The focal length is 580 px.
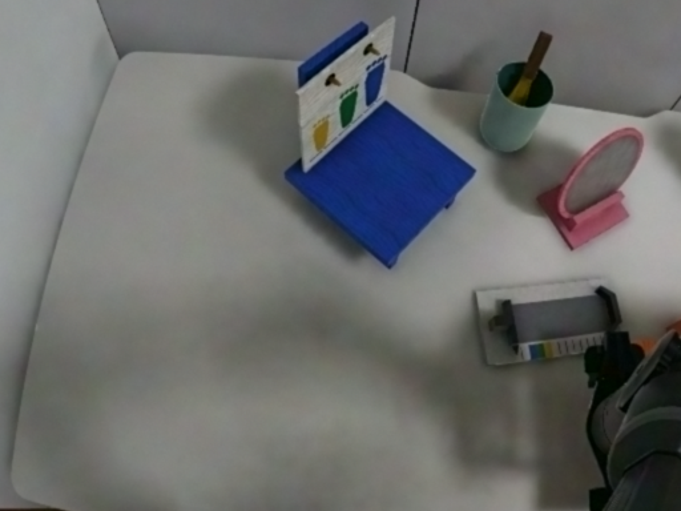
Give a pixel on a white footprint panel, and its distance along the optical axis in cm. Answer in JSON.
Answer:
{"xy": [355, 95], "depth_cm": 56.7}

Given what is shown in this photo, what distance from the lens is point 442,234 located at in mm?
665

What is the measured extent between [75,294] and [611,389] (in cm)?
56.9

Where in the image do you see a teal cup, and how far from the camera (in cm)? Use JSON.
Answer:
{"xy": [515, 127], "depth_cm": 64.2}

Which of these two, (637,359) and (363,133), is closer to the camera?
(637,359)

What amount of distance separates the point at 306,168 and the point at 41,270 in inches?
13.82

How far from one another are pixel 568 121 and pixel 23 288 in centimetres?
72.3

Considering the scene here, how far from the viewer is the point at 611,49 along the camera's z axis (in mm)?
656

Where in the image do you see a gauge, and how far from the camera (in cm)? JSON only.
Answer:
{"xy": [500, 318], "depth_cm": 59.4}

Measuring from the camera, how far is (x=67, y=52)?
0.626 metres

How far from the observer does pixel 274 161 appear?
2.288 ft

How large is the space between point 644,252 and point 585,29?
0.292m

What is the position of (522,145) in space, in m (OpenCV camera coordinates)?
(0.226, -0.136, 0.688)

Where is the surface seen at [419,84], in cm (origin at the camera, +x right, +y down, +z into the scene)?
(10.4, -22.9, 74.6)

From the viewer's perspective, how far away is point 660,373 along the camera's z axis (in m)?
0.265

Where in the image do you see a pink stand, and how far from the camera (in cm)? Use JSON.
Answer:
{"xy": [575, 225], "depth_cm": 64.1}

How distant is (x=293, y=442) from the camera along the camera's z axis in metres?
0.577

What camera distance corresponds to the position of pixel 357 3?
0.648m

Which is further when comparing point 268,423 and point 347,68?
point 268,423

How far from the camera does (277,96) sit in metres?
0.734

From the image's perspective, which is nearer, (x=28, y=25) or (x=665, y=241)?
(x=28, y=25)
